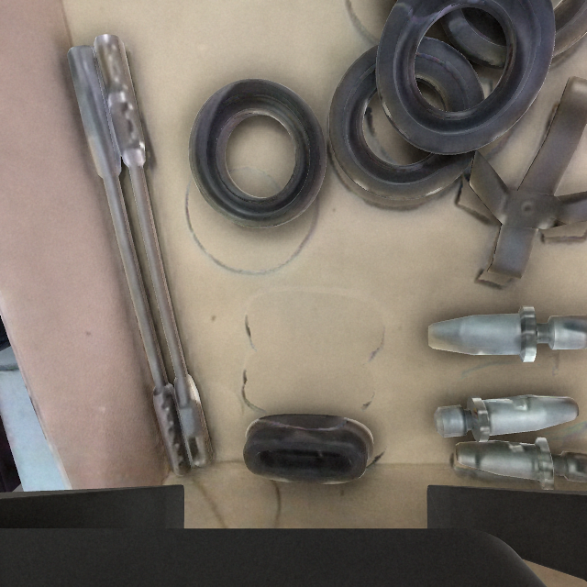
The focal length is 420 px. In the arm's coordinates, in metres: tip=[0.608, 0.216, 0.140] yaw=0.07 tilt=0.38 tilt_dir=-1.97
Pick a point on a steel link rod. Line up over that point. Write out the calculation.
Steel link rod: at (114, 63)
Going straight down, the gripper lands at: (327, 396)
Gap right in the image: about -0.069 m
Gap up in the image: about 0.116 m
Image right, in the arm's axes = (cos(yaw), sin(yaw)) = (cos(0.07), sin(0.07)) = (0.998, 0.070)
Image up, in the arm's axes = (-sin(yaw), cos(yaw)) = (-0.070, 0.998)
Move = gap right * image right + gap up * image up = -0.069 * (0.998, 0.070) + 0.116 * (-0.070, 0.998) = (-0.077, 0.111) m
Goal = tip + move = (0.608, 0.216) + (-0.077, 0.111) = (0.531, 0.327) m
Distance to move = sqrt((-0.077)^2 + 0.111^2) = 0.135 m
Lined up already (within 0.02 m)? 0.135 >= 0.02, so no
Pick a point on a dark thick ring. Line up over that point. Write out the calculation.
Dark thick ring: at (339, 437)
Going straight down, the gripper lands at: (327, 396)
Gap right in the image: about 0.005 m
Gap up in the image: about -0.008 m
Image right, in the arm's axes = (cos(yaw), sin(yaw)) = (cos(0.07), sin(0.07)) = (0.998, 0.070)
Image up, in the arm's axes = (-sin(yaw), cos(yaw)) = (-0.070, 0.998)
Move = gap right * image right + gap up * image up = 0.005 * (0.998, 0.070) + (-0.008) * (-0.070, 0.998) = (0.006, -0.008) m
Goal = tip + move = (0.608, 0.216) + (0.006, -0.008) = (0.614, 0.208) m
Distance to move = sqrt(0.006^2 + (-0.008)^2) = 0.010 m
Lined up already (within 0.02 m)? 0.010 < 0.02, so yes
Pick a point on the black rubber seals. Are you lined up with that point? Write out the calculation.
Black rubber seals: at (359, 158)
Going straight down, the gripper lands at: (327, 396)
Gap right in the image: about 0.008 m
Gap up in the image: about 0.088 m
Image right, in the arm's axes = (cos(yaw), sin(yaw)) = (cos(0.07), sin(0.07)) = (0.998, 0.070)
Image up, in the arm's axes = (-sin(yaw), cos(yaw)) = (-0.070, 0.998)
Move = gap right * image right + gap up * image up = 0.008 * (0.998, 0.070) + 0.088 * (-0.070, 0.998) = (0.002, 0.088) m
Goal = tip + move = (0.608, 0.216) + (0.002, 0.088) = (0.610, 0.304) m
Distance to move = sqrt(0.002^2 + 0.088^2) = 0.088 m
Lined up (within 0.02 m)? 0.088 >= 0.02, so no
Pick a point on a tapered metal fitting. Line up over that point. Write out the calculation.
Tapered metal fitting: at (551, 412)
Going straight down, the gripper lands at: (327, 396)
Gap right in the image: about 0.075 m
Gap up in the image: about 0.008 m (measured parallel to the ground, though from here the point appears below the landing spot)
Image right, in the arm's axes = (cos(yaw), sin(yaw)) = (cos(0.07), sin(0.07)) = (0.998, 0.070)
Image up, in the arm's axes = (-sin(yaw), cos(yaw)) = (-0.070, 0.998)
Move = gap right * image right + gap up * image up = 0.075 * (0.998, 0.070) + 0.008 * (-0.070, 0.998) = (0.074, 0.013) m
Goal = tip + move = (0.608, 0.216) + (0.074, 0.013) = (0.682, 0.229) m
Distance to move = sqrt(0.074^2 + 0.013^2) = 0.075 m
Lined up already (within 0.02 m)? 0.075 >= 0.02, so no
